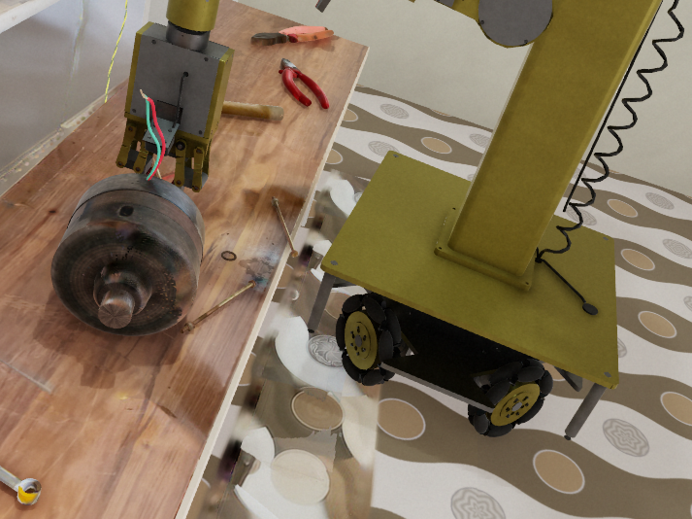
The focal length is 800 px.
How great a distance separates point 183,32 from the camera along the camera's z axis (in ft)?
2.533

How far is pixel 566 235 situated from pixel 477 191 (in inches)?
8.03

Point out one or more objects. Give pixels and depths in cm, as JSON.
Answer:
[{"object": "red handled pliers", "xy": [285, 73], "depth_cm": 136.3}, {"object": "hammer", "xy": [229, 109], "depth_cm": 119.2}, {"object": "steel ring spanner", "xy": [16, 484], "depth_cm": 59.4}, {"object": "dark grey cylinder", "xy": [108, 186], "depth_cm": 74.5}]

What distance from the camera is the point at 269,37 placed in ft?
4.853

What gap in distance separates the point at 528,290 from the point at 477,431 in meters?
0.267

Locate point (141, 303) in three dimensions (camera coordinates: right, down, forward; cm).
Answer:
(-18.2, 3.9, 71.0)

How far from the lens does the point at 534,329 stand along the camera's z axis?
4.210 ft

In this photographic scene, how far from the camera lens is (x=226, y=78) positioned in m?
0.819

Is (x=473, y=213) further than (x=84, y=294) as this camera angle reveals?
Yes

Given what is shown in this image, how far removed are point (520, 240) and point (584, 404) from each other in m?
0.287

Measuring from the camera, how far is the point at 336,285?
1.472m

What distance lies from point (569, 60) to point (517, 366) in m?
0.519

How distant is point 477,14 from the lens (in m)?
0.769

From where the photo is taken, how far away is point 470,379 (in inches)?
53.29

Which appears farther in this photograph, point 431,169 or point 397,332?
point 431,169

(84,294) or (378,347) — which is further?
(378,347)

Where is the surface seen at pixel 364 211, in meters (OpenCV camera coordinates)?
(0.033, -0.087, 1.437)

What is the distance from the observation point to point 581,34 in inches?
45.71
